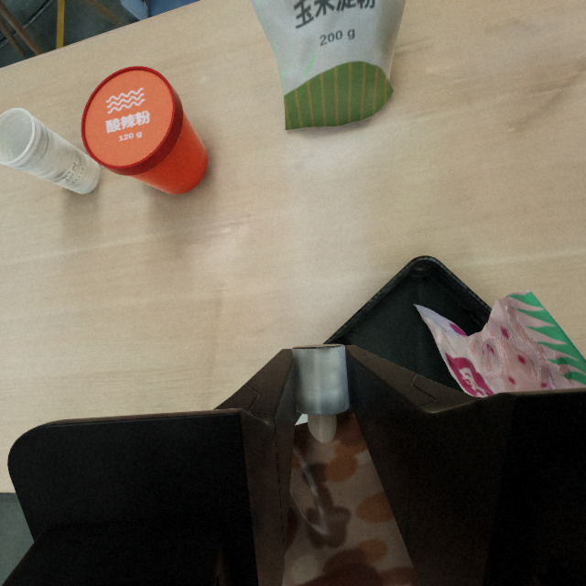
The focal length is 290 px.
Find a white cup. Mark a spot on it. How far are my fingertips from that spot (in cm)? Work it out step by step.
Where the fingertips would meet: at (313, 362), depth ≈ 11.0 cm
White cup: at (12, 141), depth ≈ 38.1 cm
Ahead = object depth - fingertip depth = 38.1 - 11.0 = 27.1 cm
Right of the fingertips ≈ -37.3 cm
Down from the fingertips ≈ -22.3 cm
Total distance = sqrt(ahead^2 + right^2 + down^2) = sqrt(27.1^2 + (-37.3)^2 + (-22.3)^2) = 51.2 cm
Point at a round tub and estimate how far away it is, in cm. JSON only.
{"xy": [168, 177], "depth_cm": 35.8}
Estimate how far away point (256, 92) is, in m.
0.405
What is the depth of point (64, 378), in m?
0.423
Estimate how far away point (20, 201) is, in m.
0.473
